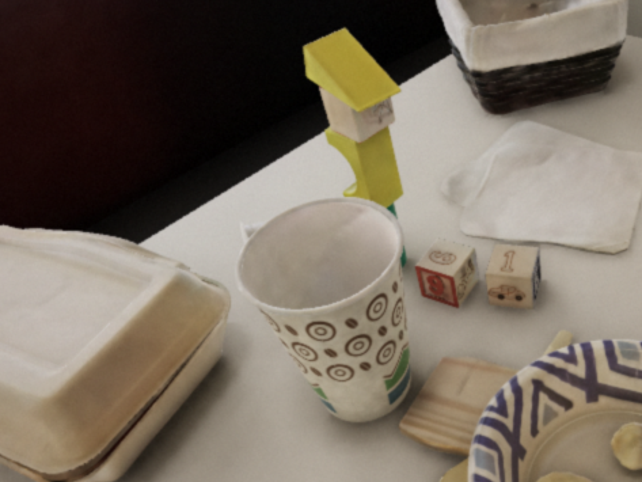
- How about the patterned paper cup at pixel 337,255, does it exceed 50 mm across? Write 1 for yes and 0 for no.
- 1
- Is the patterned paper cup at pixel 337,255 nearer to the camera than the white napkin at pixel 525,131, or the other way round? Tell me briefly.
- The patterned paper cup, by the look of it.
- How long is the patterned paper cup at pixel 337,255 please? Tell me briefly.
- I'd say 125 mm.
